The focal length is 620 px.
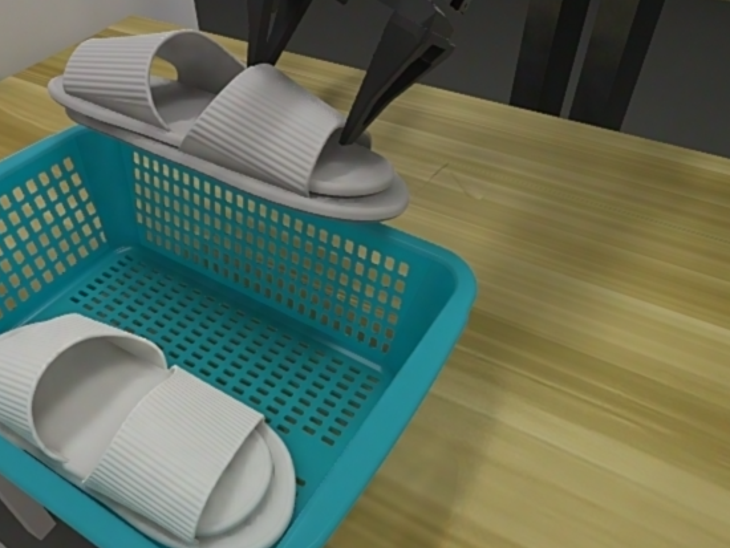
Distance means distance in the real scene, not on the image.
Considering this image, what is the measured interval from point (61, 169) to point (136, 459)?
254 mm

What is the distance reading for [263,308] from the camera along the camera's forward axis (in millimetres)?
486

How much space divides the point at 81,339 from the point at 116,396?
5.4cm

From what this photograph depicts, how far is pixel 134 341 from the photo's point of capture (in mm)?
416

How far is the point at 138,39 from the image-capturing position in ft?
1.231

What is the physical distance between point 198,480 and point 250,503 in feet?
0.119

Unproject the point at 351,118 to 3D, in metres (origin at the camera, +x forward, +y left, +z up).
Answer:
(0.341, 0.008, 0.084)

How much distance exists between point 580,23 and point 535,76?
3.43 inches

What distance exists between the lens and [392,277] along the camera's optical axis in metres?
0.416

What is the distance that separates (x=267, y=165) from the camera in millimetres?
334

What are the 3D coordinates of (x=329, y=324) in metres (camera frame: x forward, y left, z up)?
(0.461, 0.026, -0.038)

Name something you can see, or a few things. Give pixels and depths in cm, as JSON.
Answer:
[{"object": "grey slipper", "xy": [236, 149], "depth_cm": 33.9}, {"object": "white slipper", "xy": [169, 421], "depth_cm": 34.8}, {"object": "blue plastic basket", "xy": [426, 328], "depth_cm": 40.6}]

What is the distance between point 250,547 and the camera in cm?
34.2

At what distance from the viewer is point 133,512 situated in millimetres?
352

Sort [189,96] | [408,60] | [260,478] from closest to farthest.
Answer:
[408,60]
[260,478]
[189,96]

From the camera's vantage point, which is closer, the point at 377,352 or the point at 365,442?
the point at 365,442

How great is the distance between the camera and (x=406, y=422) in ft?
0.997

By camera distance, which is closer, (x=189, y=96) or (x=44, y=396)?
(x=44, y=396)
